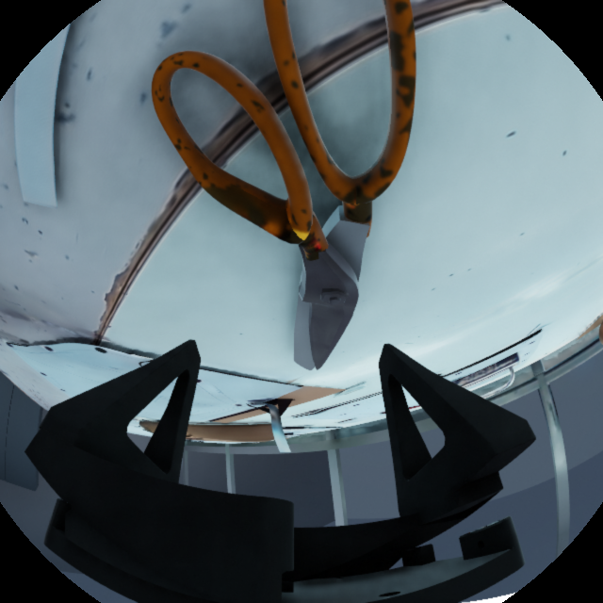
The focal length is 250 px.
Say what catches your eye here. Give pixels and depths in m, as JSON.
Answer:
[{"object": "pale blue pattern sheet", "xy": [217, 386], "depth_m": 0.316}, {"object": "orange handled scissors", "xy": [336, 248], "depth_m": 0.108}, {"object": "weight", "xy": [516, 360], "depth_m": 0.391}, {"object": "pale blue strip", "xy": [43, 194], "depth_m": 0.064}]

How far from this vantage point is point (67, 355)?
0.214 meters

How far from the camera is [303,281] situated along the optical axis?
0.124m

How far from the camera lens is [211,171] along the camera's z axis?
0.074 meters

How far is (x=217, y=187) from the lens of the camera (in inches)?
2.98

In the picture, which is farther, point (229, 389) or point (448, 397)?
point (229, 389)

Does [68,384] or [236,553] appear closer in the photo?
[236,553]

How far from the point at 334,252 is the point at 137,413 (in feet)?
0.319

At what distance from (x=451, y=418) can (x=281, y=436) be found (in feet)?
1.043

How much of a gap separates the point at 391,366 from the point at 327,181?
0.259 feet

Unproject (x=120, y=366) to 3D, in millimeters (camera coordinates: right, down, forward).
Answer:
(-220, 78, 241)

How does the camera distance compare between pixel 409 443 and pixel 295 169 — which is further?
pixel 409 443

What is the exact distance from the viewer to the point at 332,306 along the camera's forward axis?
13.7 cm

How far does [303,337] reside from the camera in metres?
0.185

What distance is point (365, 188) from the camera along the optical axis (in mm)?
80

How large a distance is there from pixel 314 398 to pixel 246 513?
422mm

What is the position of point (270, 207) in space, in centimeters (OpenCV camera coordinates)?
(-1.1, -3.3, 8.3)

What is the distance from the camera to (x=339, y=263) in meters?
0.105
